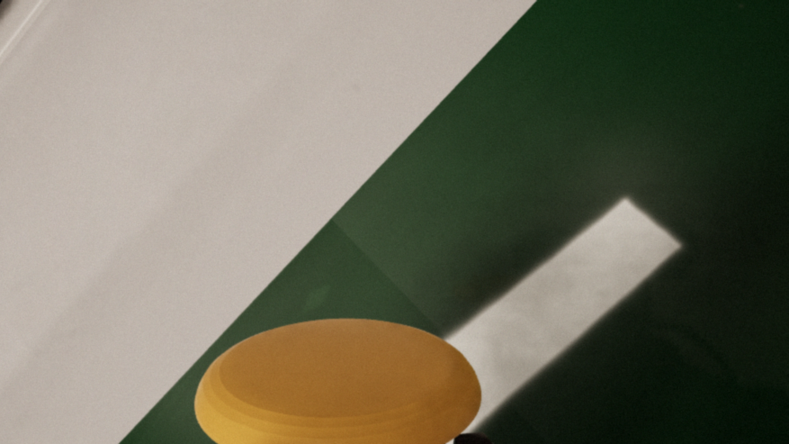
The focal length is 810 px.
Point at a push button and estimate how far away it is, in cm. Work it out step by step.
Pixel: (347, 416)
Endpoints: (197, 418), (475, 418)
Span in pixels = 475 - 197 = 278 px
Actual span ≈ 3.4 cm
Distance from the camera = focal length × actual span / span in pixels = 810 × 3.4 / 278 = 9.9 cm
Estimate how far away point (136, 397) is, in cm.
31.3
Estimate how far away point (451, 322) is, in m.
0.206
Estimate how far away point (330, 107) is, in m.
0.288
